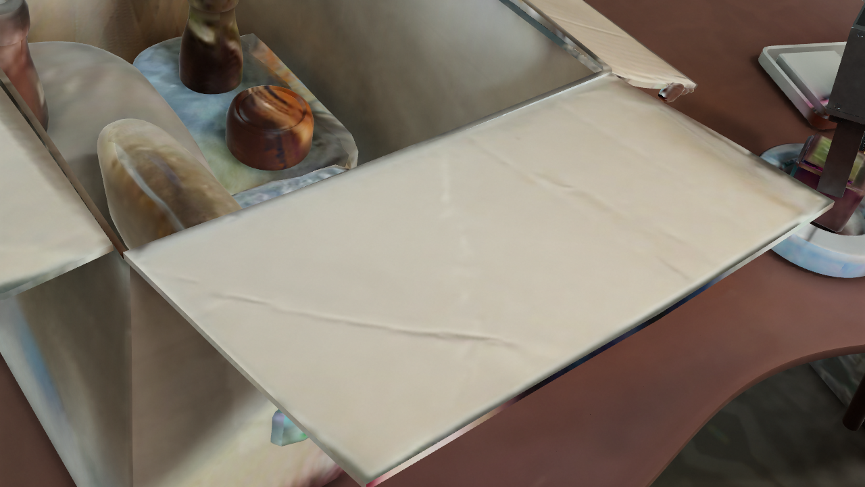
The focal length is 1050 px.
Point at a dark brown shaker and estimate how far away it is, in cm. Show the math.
Pixel: (201, 69)
Edges: (180, 48), (241, 51)
Size in the image = √((241 - 180)² + (51 - 48)²) = 61 px
Actual size ≈ 4.9 cm
Depth = focal length × actual size / size in the image = 1050 × 4.9 / 61 = 84.3 cm
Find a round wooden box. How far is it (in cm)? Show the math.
Pixel: (258, 112)
Edges: (225, 127), (313, 127)
Size in the image = 313 - 225 = 88 px
Actual size ≈ 6.7 cm
Depth = focal length × actual size / size in the image = 1050 × 6.7 / 88 = 79.9 cm
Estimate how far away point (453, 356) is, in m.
0.439
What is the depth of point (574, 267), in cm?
48.7
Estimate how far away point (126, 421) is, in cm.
55.7
